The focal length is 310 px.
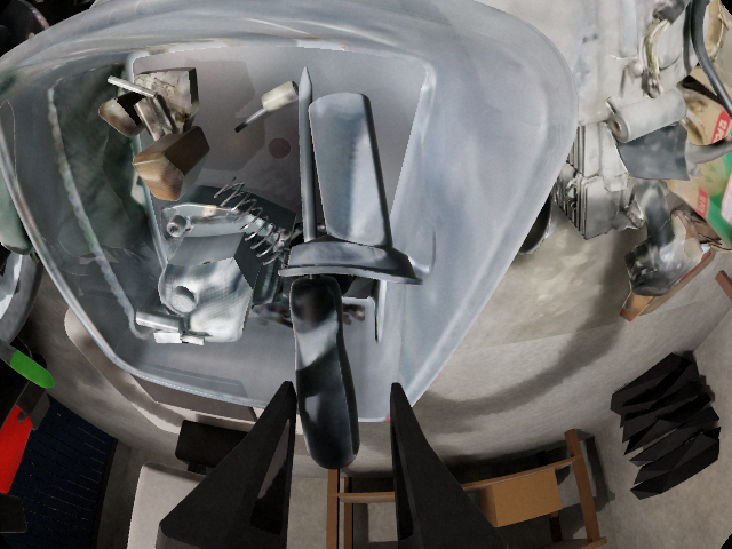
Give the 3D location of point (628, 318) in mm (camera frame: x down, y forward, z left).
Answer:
(109, 563, -647)

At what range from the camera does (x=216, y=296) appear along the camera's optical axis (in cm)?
12.0

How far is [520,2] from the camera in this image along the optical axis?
10.4 cm

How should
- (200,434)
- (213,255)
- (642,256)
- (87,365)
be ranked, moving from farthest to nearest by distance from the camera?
(87,365)
(200,434)
(642,256)
(213,255)

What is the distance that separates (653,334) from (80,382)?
8.059 ft

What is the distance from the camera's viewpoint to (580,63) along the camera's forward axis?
5.30 inches

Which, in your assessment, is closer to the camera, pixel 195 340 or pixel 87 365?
pixel 195 340

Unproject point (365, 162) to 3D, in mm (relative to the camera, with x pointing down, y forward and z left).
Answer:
(-34, 91, 0)

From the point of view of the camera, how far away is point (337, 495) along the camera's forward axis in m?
1.411

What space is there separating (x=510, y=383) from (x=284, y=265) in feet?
3.031

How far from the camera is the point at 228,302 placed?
0.123 m

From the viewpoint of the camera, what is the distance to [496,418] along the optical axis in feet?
3.523

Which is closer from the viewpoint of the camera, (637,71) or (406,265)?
(406,265)

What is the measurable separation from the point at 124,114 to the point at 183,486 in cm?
48.3

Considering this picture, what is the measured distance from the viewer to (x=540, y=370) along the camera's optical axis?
0.797 m

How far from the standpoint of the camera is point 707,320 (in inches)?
28.83

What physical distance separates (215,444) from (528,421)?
1293 millimetres
